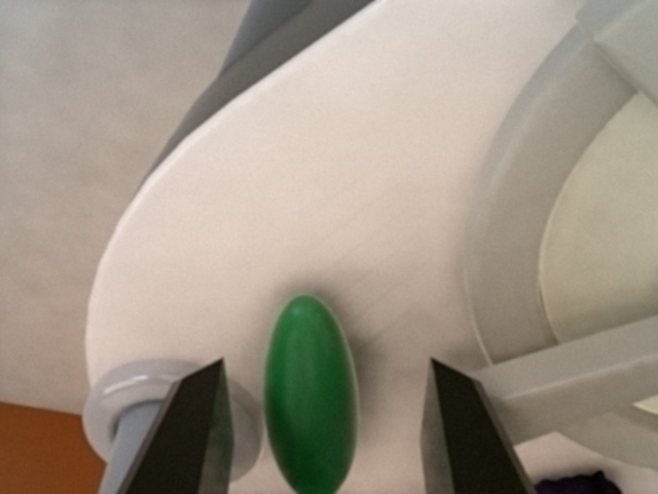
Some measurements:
> Work out how far the green ellipsoid @ x=307, y=331 is from the camera's viewpoint. Answer in inches. Round it. Spell it out.
five inches
> What's the range from the camera to the spot at pixel x=346, y=312, in inches? Round it. Spell it out.
six inches
> Of the spot at pixel x=527, y=490 and the spot at pixel x=643, y=249, which one is farther from the camera?
the spot at pixel x=643, y=249
> what depth is the spot at pixel x=583, y=384 at
Answer in inches. Round it. Spell it out.
five inches
> From the camera's viewpoint, is the spot at pixel x=633, y=282 closer in than the spot at pixel x=617, y=42?
no
> For this image, determine the depth of the spot at pixel x=386, y=397. Answer in inches. Round it. Spell it out.
six inches
